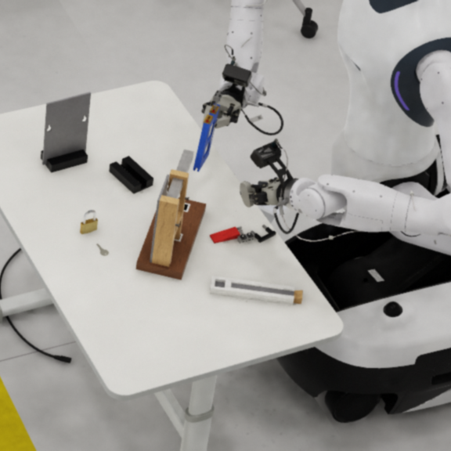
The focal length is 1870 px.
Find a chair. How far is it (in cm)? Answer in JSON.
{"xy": [309, 32], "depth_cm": 611.3}
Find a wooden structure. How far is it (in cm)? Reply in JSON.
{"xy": [164, 243], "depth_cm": 429.2}
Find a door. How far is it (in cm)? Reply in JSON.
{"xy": [203, 152], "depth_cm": 443.7}
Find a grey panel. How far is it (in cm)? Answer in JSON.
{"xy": [69, 138], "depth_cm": 457.7}
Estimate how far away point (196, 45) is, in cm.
605.1
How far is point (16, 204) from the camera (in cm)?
448.7
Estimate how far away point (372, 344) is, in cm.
466.2
